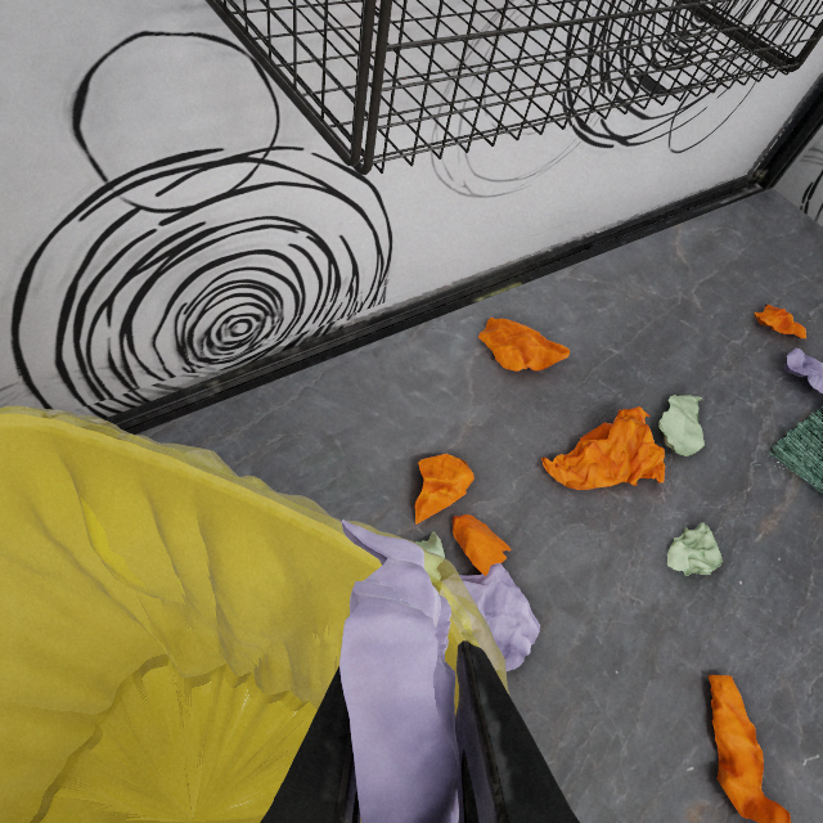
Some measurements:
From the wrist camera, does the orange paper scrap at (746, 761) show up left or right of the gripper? Right, as far as I can tell.
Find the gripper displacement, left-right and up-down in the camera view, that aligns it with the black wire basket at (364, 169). The offset is 1.6 centimetres to the left and 6.5 centimetres up.
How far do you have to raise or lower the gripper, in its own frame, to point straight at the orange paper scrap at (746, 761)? In the tool frame, the vertical correction needed to align with the orange paper scrap at (746, 761) is 30.8 centimetres down.
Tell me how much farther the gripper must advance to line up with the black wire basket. Around 14.0 centimetres to go.
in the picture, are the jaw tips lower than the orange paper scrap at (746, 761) No.
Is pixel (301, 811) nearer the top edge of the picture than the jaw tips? No.
